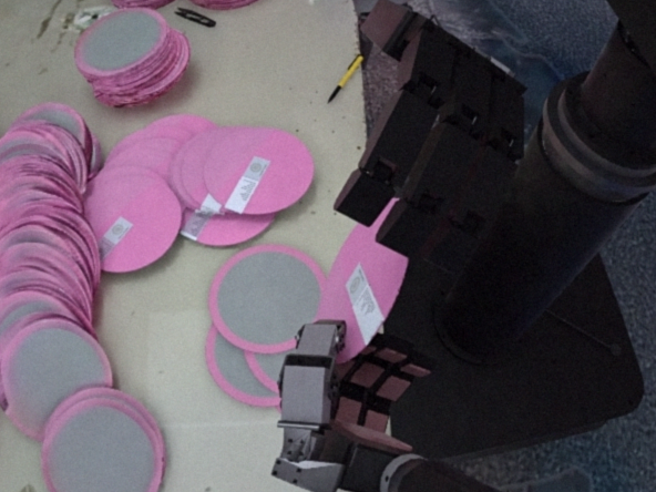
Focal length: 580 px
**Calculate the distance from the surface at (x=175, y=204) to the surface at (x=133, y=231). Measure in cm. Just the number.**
7.3

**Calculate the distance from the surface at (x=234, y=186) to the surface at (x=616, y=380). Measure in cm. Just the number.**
88.0

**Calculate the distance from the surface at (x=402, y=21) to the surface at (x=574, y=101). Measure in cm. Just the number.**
30.7

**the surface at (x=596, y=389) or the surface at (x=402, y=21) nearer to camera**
surface at (x=402, y=21)

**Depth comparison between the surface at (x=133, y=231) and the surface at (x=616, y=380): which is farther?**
surface at (x=616, y=380)

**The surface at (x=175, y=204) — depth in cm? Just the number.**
83.4

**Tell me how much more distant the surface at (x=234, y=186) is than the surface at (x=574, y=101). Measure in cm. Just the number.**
22.9

